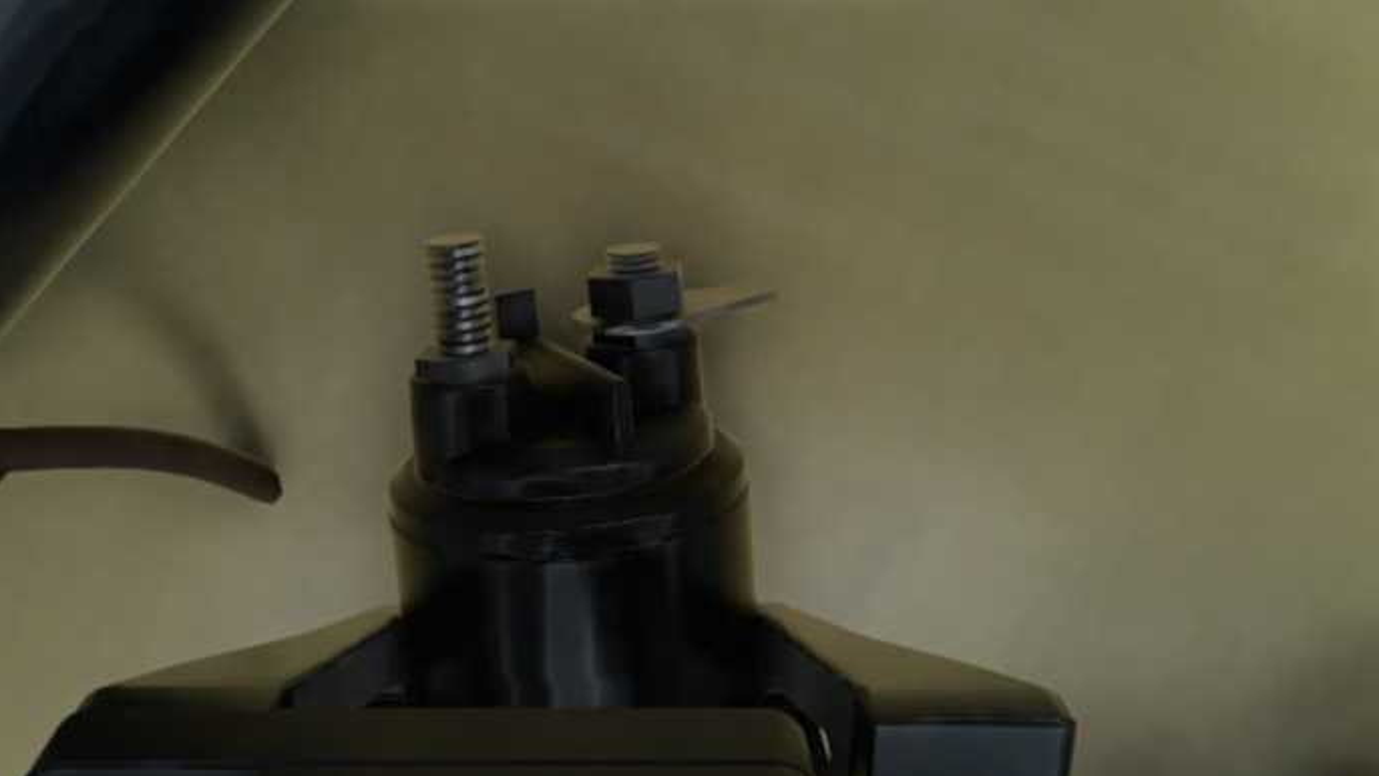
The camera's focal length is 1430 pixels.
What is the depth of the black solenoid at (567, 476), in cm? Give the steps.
True span ~ 4.7 cm
Edge pixels: (398, 468), (749, 485)
Span in the image = sqrt((749 - 398)**2 + (485 - 468)**2) = 351 px
Distance from the camera = focal length * true span / span in the image = 1430 * 4.7 / 351 = 19.1 cm
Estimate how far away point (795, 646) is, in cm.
16.8
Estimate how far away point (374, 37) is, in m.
0.202
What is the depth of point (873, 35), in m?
0.200
